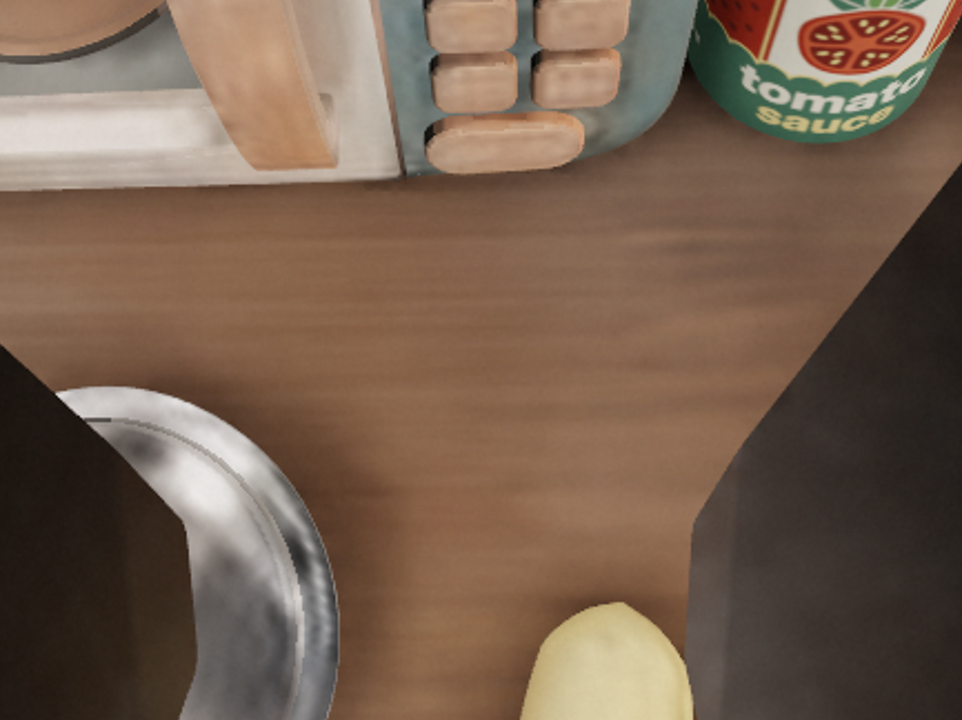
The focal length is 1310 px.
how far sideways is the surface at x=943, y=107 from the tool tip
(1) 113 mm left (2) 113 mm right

2

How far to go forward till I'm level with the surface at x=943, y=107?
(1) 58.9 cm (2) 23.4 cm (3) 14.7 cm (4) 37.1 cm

2

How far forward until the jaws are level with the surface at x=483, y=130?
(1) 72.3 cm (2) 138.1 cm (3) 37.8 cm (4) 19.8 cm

4

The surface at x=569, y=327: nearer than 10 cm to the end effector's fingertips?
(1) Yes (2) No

2

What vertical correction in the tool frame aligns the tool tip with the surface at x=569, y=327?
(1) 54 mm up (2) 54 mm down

2

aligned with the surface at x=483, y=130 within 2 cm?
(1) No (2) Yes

2

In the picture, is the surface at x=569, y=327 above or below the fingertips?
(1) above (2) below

1

